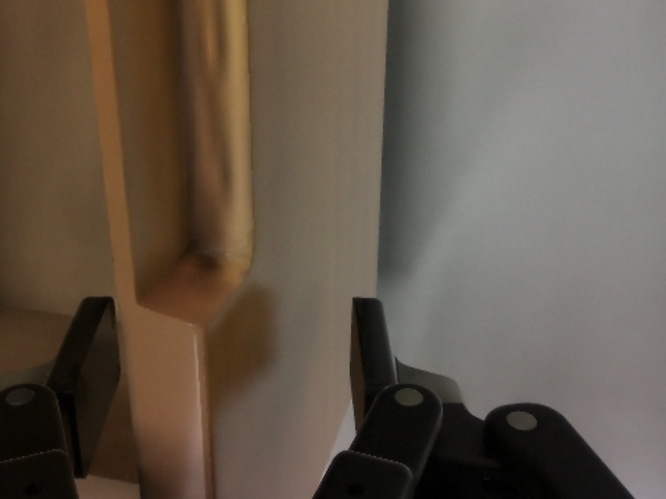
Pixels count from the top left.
- the spot at column 308, row 293-the spot at column 547, row 31 closer to camera: The spot at column 308, row 293.
- farther one between the spot at column 311, row 352 and the spot at column 476, row 280: The spot at column 476, row 280.
- distance from camera to the spot at column 577, row 275: 283 mm.
- farthest of the spot at column 594, row 355 and the spot at column 172, row 473: The spot at column 594, row 355.
- distance between the spot at column 308, row 293 and the spot at column 311, row 352: 17 mm.
